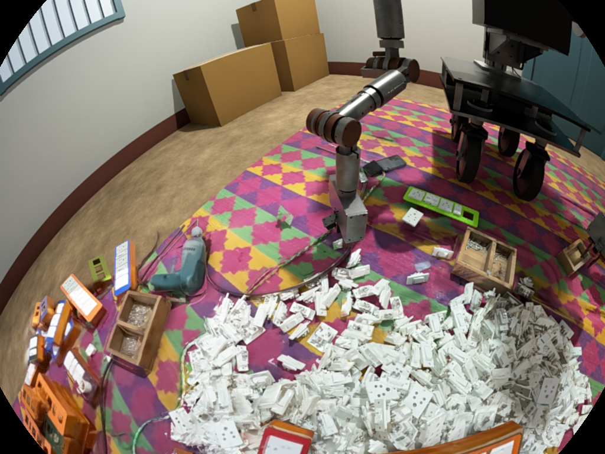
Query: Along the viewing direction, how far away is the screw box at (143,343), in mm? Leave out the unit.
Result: 443
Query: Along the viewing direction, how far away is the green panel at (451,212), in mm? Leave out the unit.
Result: 598
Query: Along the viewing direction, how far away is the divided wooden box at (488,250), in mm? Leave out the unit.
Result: 499
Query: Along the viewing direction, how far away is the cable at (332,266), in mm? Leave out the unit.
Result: 549
